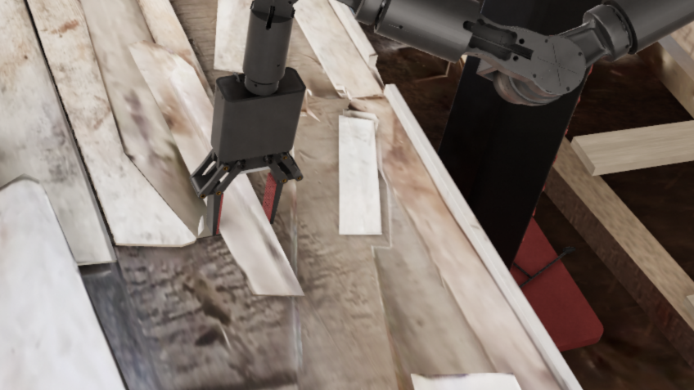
Operator: Can you tell how far the pale wood board located at (128,216) is from the camera, in centimetres? Digits only.
Robot: 156
Operator: How long would a straight line from the long whitish wood plank located at (26,250) to the point at (127,135) be, in centimetres? Digits only.
Robot: 27
Operator: Which is farther away in this picture, the wooden slat rack located at (610,223) or the white wood strip located at (362,204)?
Robot: wooden slat rack
Operator: Tell me the distance from the camera to the long whitish wood plank located at (26,250). (in centimetres) Digits only.
Robot: 144
Operator: camera-to-point at (79,6) minus camera-to-point at (31,196), in centimetres? Digits only.
Robot: 33
Operator: distance from camera to the point at (614,266), in centimetres? Digits only.
Robot: 265
